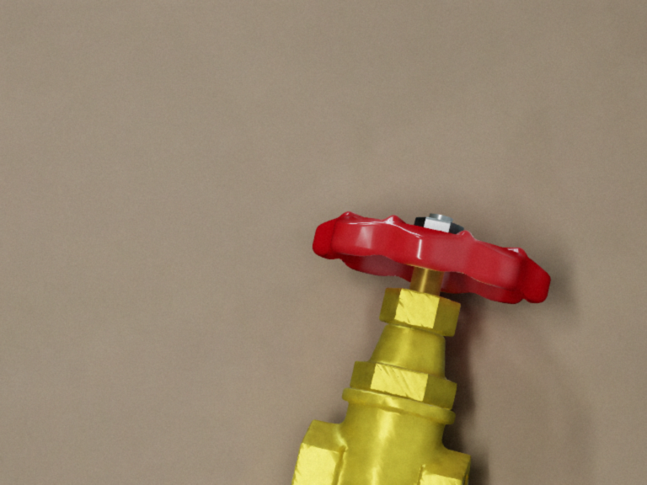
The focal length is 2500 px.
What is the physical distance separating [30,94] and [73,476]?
0.334ft

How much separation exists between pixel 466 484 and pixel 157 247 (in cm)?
9.9

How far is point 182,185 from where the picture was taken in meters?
0.619

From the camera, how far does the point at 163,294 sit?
608 mm

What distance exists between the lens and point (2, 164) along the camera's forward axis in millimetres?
624

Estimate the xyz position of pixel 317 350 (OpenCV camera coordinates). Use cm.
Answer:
(-0.2, 2.6, 60.1)

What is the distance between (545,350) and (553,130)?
2.29 inches

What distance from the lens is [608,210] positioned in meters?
0.611

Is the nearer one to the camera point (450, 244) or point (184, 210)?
point (450, 244)

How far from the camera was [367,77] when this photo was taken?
0.628 m

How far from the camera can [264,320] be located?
0.604 meters

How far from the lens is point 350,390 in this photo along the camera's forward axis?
0.569 metres

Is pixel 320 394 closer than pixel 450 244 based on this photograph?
No

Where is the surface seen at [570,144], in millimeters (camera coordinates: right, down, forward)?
(61, -24, 618)

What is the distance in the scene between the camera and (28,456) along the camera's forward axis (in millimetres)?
594

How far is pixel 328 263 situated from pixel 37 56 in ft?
0.308

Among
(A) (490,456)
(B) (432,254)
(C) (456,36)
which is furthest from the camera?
(C) (456,36)
